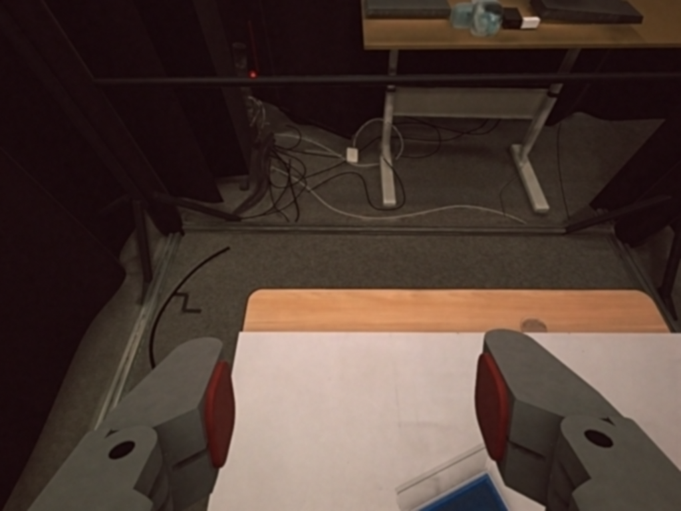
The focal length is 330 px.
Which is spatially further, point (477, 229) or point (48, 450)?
point (477, 229)

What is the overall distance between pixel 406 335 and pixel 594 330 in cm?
35.3

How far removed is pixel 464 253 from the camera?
140.7 centimetres

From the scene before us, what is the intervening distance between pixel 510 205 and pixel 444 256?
0.446 meters

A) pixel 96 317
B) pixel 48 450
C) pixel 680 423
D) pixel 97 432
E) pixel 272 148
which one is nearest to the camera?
pixel 97 432

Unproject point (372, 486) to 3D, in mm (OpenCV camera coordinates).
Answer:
(46, 330, 477)

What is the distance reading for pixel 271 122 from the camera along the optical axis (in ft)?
6.283

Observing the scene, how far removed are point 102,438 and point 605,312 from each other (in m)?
0.792

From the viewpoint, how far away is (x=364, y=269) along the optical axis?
4.500 ft

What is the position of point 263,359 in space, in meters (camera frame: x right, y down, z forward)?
(-0.133, 0.180, 0.578)

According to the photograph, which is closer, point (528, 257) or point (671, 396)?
point (671, 396)

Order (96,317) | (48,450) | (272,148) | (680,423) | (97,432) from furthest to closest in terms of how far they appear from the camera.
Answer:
(272,148) > (96,317) > (48,450) > (680,423) > (97,432)

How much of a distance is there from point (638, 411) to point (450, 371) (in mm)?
290

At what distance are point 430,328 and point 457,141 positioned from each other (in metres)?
1.471

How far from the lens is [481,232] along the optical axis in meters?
1.429

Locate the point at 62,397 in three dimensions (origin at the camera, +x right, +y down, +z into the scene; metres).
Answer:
(-0.932, 0.476, 1.117)

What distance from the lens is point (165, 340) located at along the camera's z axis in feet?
4.000

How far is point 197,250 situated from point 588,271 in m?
1.628

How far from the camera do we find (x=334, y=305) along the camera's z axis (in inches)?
25.71

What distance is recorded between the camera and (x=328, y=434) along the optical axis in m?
0.513

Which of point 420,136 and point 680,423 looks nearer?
point 680,423

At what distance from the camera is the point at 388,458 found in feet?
1.626

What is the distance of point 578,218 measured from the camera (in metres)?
1.499
